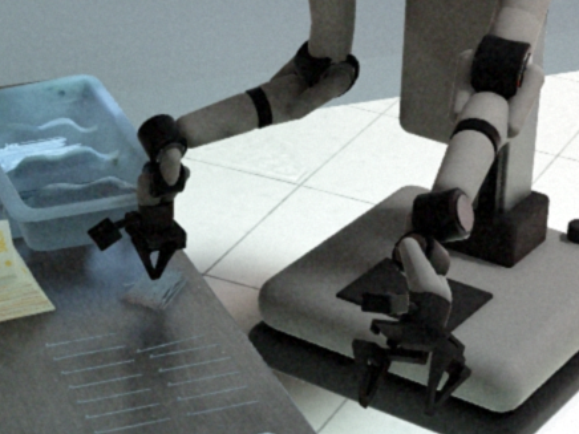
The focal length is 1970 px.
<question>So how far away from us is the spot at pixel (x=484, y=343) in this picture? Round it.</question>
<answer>I'd say 10 feet.</answer>
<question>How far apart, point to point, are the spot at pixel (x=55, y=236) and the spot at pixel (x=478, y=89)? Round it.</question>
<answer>I'd say 3 feet.</answer>
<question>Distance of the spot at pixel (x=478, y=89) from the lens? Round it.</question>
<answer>It's roughly 9 feet from the lens.</answer>
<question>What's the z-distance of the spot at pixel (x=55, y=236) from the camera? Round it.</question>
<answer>It's roughly 11 feet from the lens.</answer>
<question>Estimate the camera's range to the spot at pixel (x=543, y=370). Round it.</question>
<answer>Maybe 10 feet.</answer>
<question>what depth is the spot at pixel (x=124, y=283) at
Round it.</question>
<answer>Roughly 10 feet.</answer>
